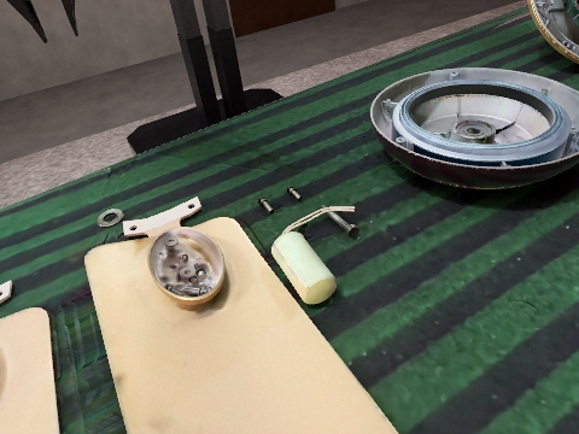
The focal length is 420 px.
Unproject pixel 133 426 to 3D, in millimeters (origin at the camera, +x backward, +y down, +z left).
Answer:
(-226, 112, 84)

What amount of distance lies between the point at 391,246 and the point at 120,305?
0.21 metres

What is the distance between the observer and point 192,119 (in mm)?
1596

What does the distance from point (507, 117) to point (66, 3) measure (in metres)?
0.63

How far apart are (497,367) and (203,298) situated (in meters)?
0.19

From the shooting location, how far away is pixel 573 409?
0.754 feet

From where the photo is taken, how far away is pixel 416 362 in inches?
10.22

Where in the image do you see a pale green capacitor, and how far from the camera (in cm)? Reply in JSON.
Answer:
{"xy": [314, 281], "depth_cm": 28.4}

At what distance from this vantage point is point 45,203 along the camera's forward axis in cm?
43.6

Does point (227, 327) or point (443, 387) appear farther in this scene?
point (227, 327)

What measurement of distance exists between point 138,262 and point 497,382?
0.26 meters

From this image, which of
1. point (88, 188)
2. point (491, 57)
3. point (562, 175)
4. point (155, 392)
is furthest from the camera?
point (491, 57)

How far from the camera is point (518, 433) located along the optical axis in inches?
8.80

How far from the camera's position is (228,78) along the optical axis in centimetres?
132.6

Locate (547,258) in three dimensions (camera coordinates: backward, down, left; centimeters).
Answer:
(-31.1, 3.0, -18.7)

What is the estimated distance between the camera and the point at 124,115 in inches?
89.09

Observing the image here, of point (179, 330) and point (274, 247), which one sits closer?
point (179, 330)

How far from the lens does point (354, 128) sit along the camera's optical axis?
1.595ft
